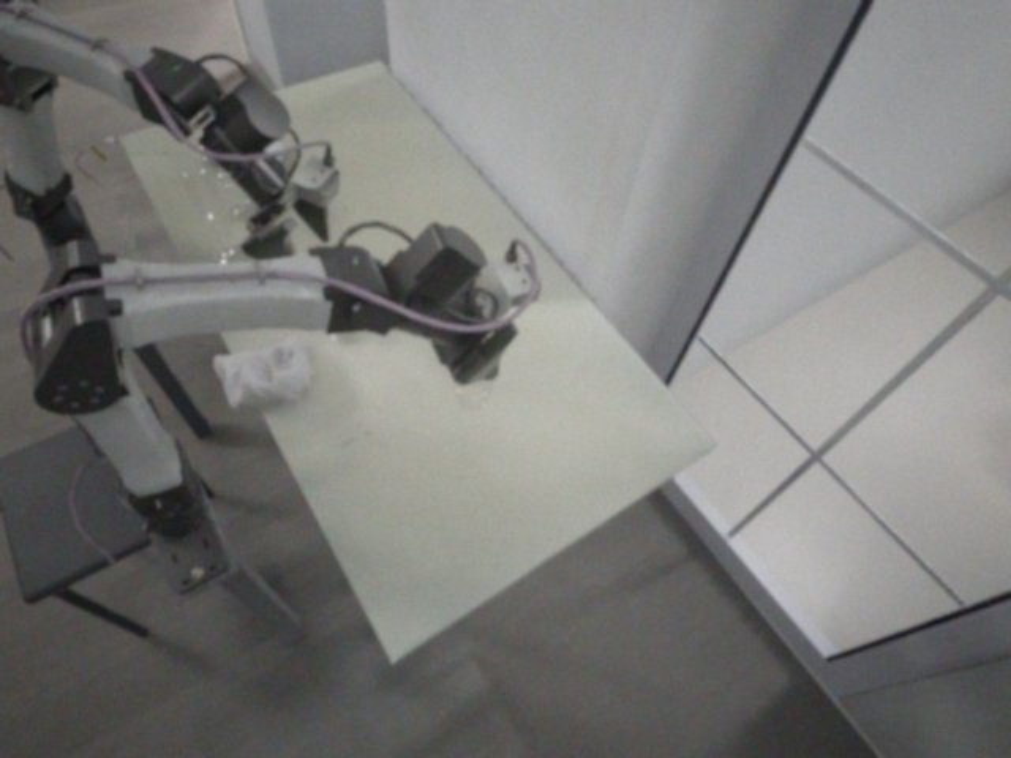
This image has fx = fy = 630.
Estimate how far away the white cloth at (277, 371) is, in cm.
101.1
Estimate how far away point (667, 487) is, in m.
1.702
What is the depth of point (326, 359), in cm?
102.3
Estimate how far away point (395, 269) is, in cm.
65.1
